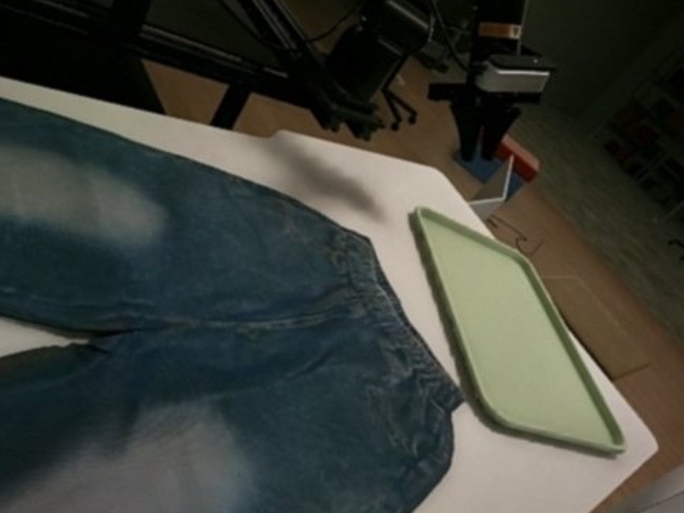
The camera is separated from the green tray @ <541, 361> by 68.2 cm.
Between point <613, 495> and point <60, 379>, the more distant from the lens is point <613, 495>.
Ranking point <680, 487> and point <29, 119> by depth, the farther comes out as point <680, 487>.
